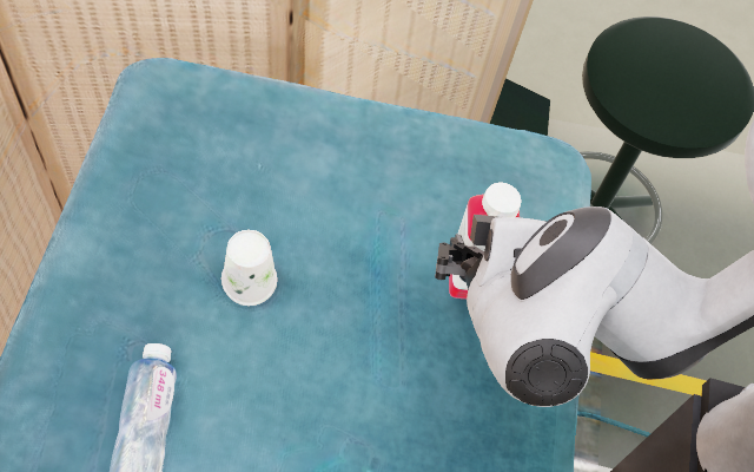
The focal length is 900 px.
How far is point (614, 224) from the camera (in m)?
0.78
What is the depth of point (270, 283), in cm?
115.6
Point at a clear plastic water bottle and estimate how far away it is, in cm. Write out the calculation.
Location: (151, 387)
Edges: (121, 410), (169, 418)
Size in pixels = √((169 - 121)² + (418 - 410)²) = 49 px
Real size ≈ 5.4 cm
Depth = focal length × real size / size in pixels = 900 × 5.4 / 49 = 99.2 cm
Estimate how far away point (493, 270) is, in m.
0.88
